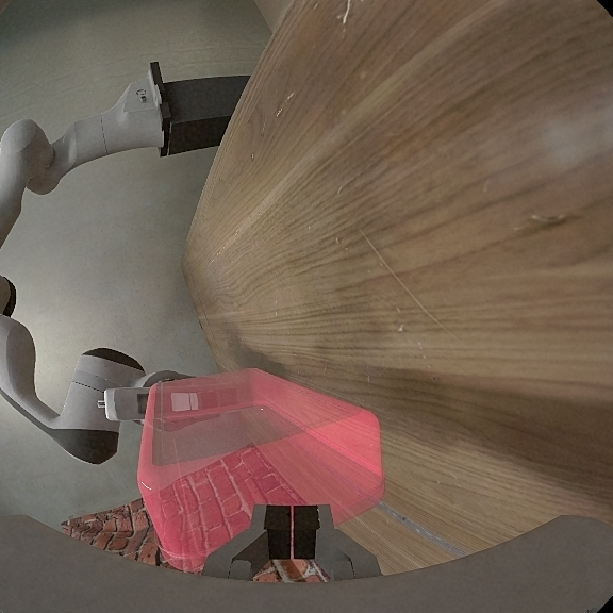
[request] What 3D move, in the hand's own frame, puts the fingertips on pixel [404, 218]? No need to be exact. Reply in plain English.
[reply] 6 cm to the right, 13 cm up and 4 cm forward, relative to the hand.
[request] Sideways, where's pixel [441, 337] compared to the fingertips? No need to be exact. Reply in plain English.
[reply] Looks like 8 cm to the right.
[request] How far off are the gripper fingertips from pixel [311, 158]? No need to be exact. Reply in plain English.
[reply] Something like 21 cm.
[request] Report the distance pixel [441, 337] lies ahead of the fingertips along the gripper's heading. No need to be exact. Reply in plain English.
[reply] About 5 cm.
